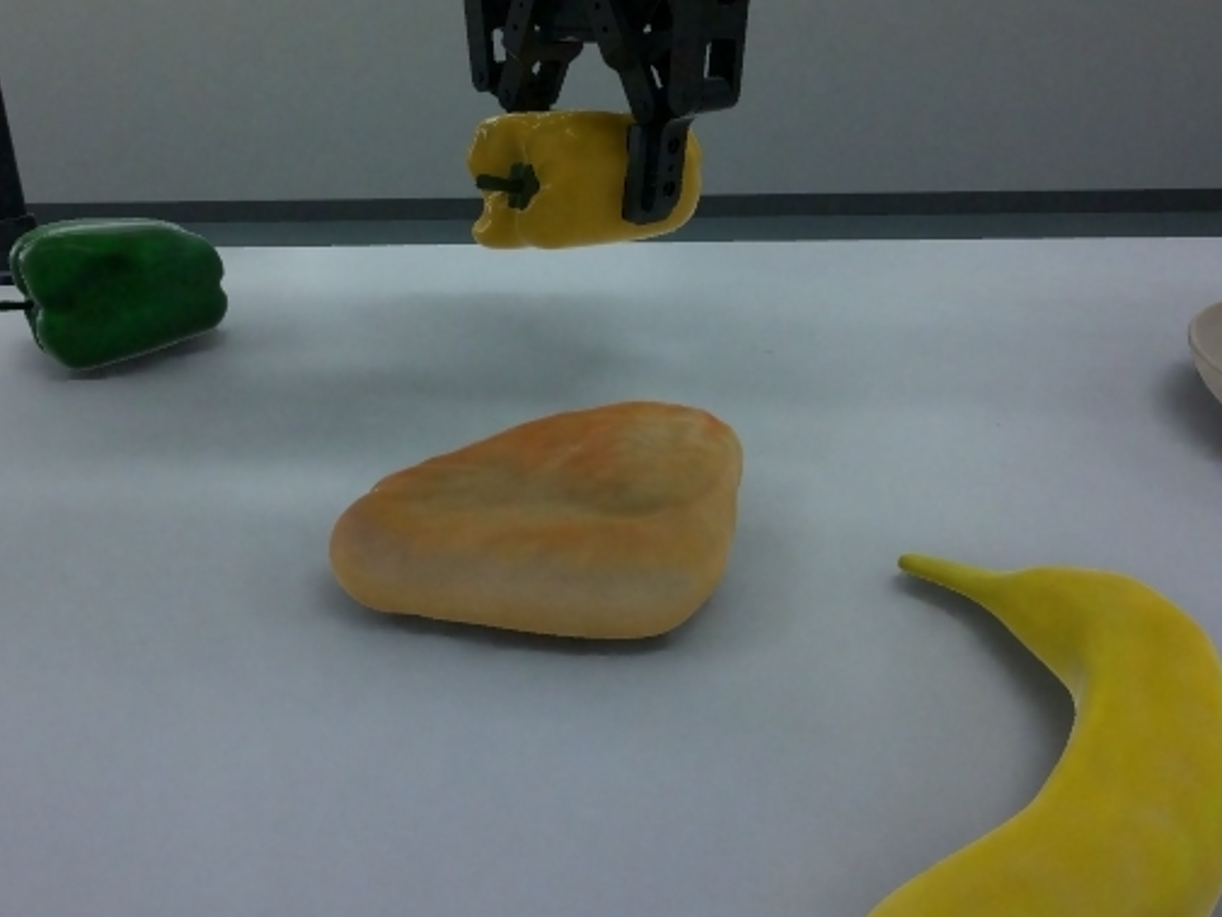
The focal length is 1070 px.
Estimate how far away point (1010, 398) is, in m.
0.44
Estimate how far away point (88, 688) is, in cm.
27.8
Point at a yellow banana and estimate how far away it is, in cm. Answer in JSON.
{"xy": [1111, 826], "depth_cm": 18.3}
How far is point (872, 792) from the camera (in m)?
0.24
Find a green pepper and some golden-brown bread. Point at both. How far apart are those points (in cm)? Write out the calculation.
Green pepper: pixel (158, 267), depth ≈ 48.9 cm
Golden-brown bread: pixel (594, 504), depth ≈ 29.6 cm
Gap in the image plane ≈ 20.9 cm
Depth gap = 48.9 - 29.6 = 19.3 cm
Straight-line distance = sqrt(gap in the image plane^2 + depth gap^2) = sqrt(20.9^2 + 19.3^2) = 28.4 cm
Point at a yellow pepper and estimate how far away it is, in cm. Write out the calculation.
Position in the image: (574, 153)
Opposite edges: (584, 111), (584, 246)
Apparent size = 246 - 111 = 135 px
True size ≈ 5.1 cm
Depth = focal length * true size / apparent size = 1070 * 5.1 / 135 = 40.4 cm
